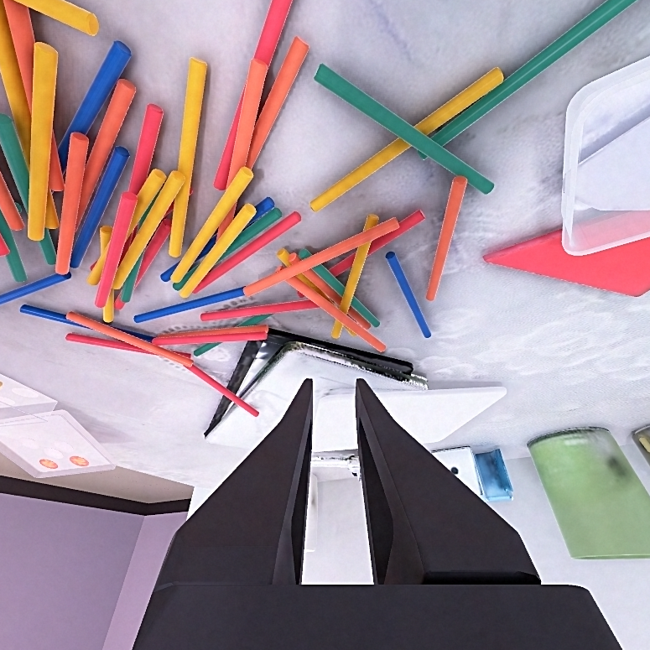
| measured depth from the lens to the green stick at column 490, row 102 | 91 millimeters |
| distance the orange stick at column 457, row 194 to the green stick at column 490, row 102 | 29 millimeters |
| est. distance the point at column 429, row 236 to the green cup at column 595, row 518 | 327 millimeters |
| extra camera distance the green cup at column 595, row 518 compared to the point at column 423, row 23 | 220 millimeters |
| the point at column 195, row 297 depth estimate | 174 millimeters |
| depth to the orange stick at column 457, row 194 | 108 millimeters |
